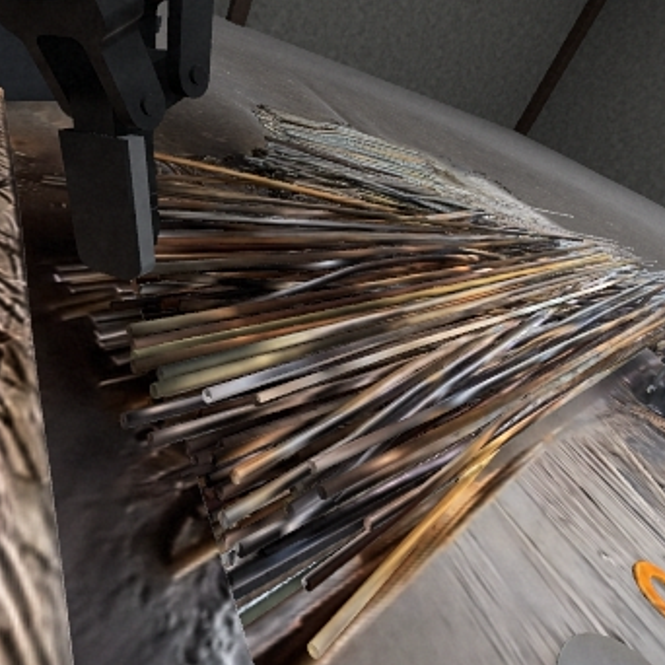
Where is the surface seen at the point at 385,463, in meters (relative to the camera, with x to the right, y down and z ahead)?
(0.024, 0.056, 0.236)

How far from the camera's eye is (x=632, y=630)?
0.316m

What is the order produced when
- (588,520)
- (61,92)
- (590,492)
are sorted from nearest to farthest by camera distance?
(61,92) < (588,520) < (590,492)

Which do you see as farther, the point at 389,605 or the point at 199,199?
the point at 199,199

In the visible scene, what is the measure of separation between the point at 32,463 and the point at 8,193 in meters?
0.165

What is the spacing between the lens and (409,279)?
0.381 m

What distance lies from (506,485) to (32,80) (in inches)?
21.59

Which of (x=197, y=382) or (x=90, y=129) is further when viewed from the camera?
(x=197, y=382)

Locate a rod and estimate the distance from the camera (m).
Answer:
[160, 387], 0.190 m

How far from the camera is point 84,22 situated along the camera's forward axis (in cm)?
8.6

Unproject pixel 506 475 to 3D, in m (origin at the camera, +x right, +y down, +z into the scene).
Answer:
(0.127, 0.098, 0.379)

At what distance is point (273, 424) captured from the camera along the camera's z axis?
0.236 meters

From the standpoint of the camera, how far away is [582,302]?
537mm

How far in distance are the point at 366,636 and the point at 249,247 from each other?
233mm

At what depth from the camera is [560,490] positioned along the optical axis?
0.392m

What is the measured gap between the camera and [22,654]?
0.376ft

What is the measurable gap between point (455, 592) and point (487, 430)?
9.1cm

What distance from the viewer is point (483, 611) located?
11.09 inches
